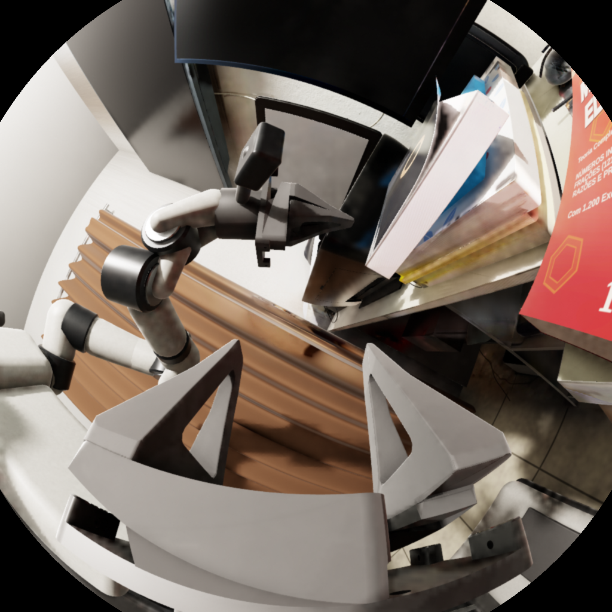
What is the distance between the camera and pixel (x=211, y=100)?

50.5 cm.

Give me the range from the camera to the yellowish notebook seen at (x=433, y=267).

22.1 cm.

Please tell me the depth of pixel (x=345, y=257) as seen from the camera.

31.6 cm.

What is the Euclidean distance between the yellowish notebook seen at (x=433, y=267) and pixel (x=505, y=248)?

8.3 cm.

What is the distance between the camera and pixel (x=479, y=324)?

38.3 cm.

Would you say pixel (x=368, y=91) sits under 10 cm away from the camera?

No.

